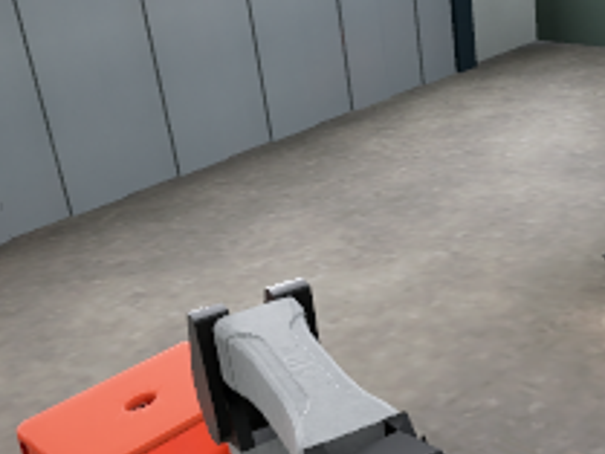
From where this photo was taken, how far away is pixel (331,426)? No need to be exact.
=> Roughly 0.56 m from the viewpoint.
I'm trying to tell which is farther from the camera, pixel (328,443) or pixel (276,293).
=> Pixel (276,293) sits farther back.
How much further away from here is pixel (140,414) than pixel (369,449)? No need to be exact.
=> I'd say 0.80 m.
